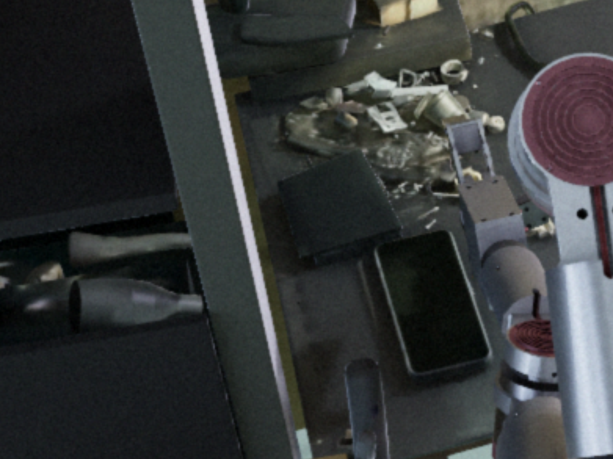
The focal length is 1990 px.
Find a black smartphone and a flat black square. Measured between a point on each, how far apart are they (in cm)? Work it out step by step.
Black smartphone: at (439, 281), depth ≈ 190.2 cm
Flat black square: at (344, 209), depth ≈ 196.9 cm
Difference in the image plane ≈ 11.1 cm
Depth difference = 196.9 − 190.2 = 6.7 cm
Distance = √(difference in the image plane² + depth difference²) = √(11.1² + 6.7²) = 13.0 cm
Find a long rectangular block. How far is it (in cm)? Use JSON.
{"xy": [450, 33], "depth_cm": 210.8}
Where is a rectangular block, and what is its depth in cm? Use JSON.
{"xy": [391, 10], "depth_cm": 212.3}
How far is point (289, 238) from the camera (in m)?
1.987
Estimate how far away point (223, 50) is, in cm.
207.9
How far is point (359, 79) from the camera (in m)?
2.117
